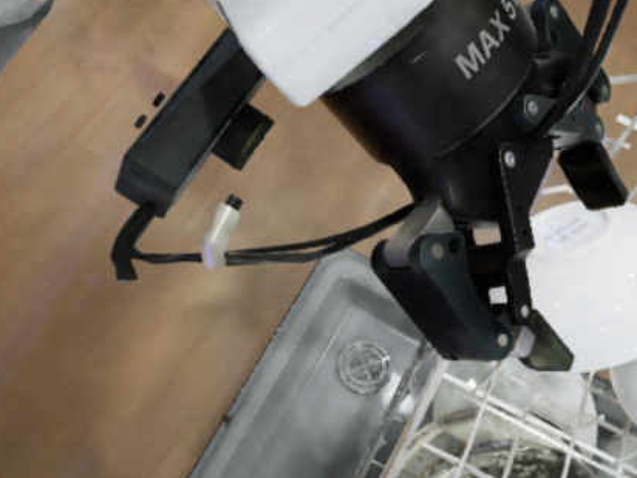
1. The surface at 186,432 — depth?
3.4 feet.
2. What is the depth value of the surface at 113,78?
4.3 feet.
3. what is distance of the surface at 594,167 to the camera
1.0 feet.
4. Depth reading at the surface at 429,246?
0.7 feet.
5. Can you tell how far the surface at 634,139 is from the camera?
4.4 feet.
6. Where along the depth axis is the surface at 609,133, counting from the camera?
4.4 feet.
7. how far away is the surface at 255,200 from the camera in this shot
4.0 feet.
